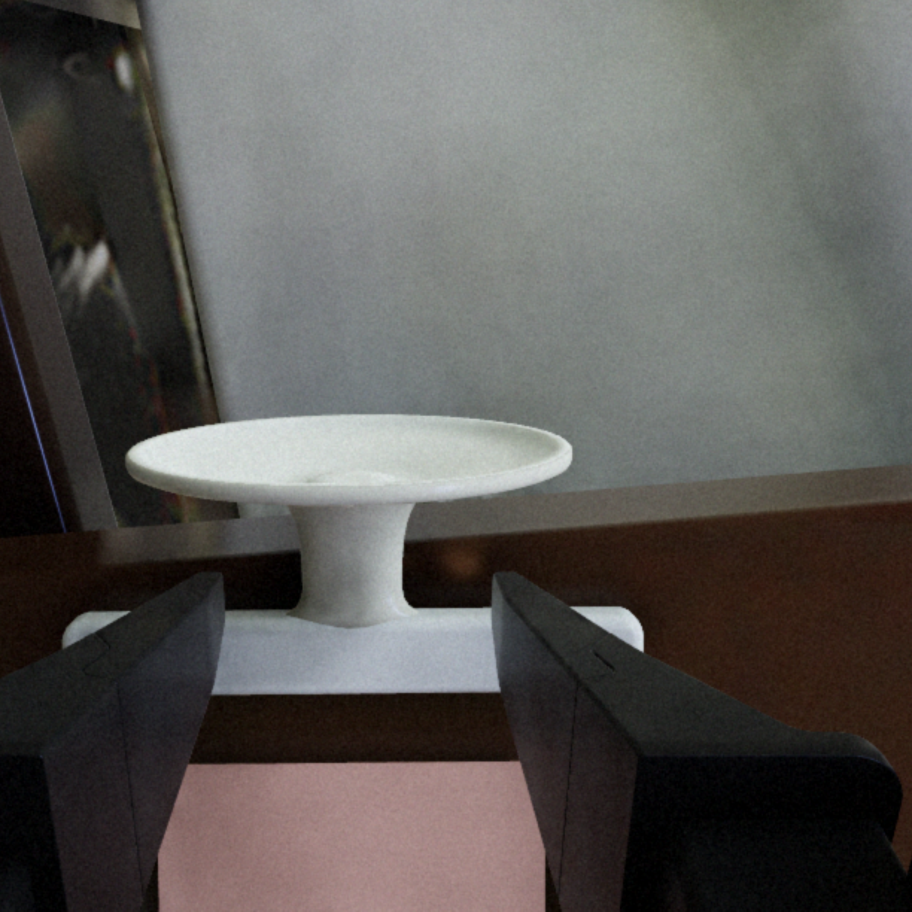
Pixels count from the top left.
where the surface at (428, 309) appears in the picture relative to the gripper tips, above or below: Above.
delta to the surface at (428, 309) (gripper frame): Right by 2.9 cm, then down by 8.1 cm, then forward by 36.5 cm.
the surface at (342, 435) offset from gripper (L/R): Left by 0.5 cm.
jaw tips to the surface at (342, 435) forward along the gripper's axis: 6.0 cm.
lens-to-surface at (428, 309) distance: 55.2 cm.
